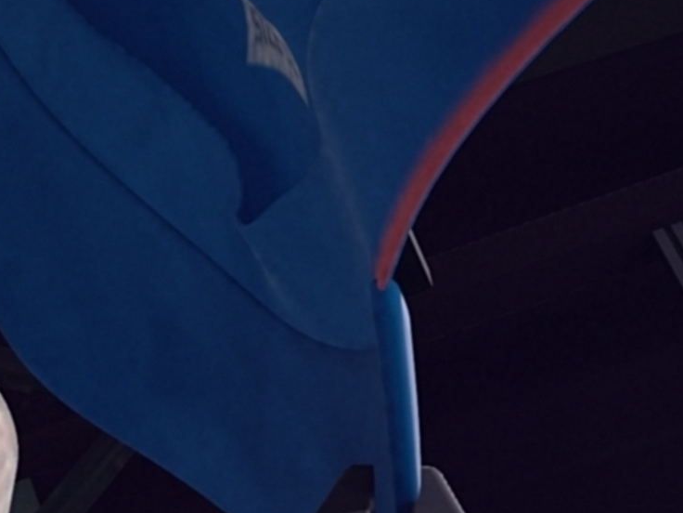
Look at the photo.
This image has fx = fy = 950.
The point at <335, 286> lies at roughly 133mm from the camera.
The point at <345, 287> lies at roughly 129mm from the camera.
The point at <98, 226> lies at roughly 200mm from the camera.
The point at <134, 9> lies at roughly 196mm from the camera.
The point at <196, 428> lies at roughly 212mm from the camera.
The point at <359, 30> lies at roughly 84mm from the camera.
